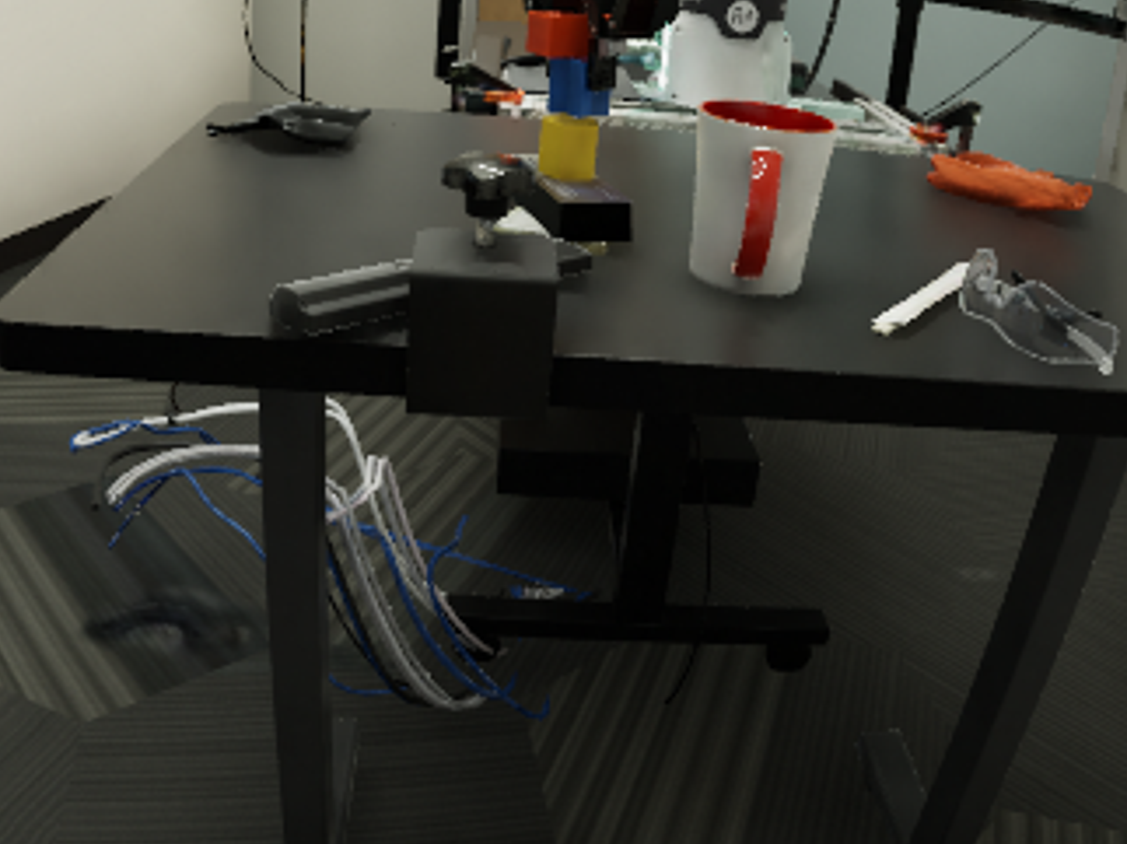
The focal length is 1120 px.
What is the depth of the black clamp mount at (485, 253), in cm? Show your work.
Physical size: about 13.9 cm
Opposite edges: (476, 416), (492, 154)
Size in the image = sqrt((492 - 476)^2 + (416 - 154)^2) = 262 px
Depth = focal length * physical size / size in the image = 1120 * 13.9 / 262 = 59.4 cm
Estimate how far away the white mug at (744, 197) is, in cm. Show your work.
Physical size: about 7.7 cm
Opposite edges: (696, 193), (818, 204)
Size in the image = sqrt((818 - 696)^2 + (204 - 193)^2) = 122 px
Depth = focal length * physical size / size in the image = 1120 * 7.7 / 122 = 70.7 cm
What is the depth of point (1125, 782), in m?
1.43
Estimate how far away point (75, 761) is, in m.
1.36
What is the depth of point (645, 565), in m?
1.57
